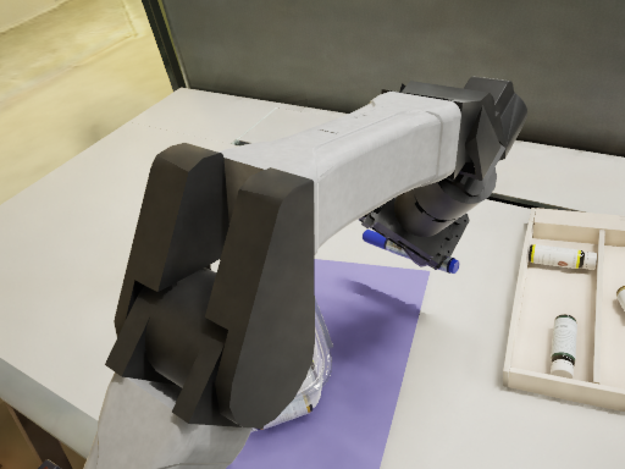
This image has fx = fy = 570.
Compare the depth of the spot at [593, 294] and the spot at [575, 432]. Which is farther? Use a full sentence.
Comparing the spot at [575, 432] and the spot at [593, 294], the more distant object is the spot at [593, 294].
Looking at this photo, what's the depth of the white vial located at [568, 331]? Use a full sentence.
The distance from the camera to the white vial located at [568, 331] comes out to 62.7 cm.
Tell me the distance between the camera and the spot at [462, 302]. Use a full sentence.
In this image, the depth of the spot at [462, 302] is roughly 72.0 cm.
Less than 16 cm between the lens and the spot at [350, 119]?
no
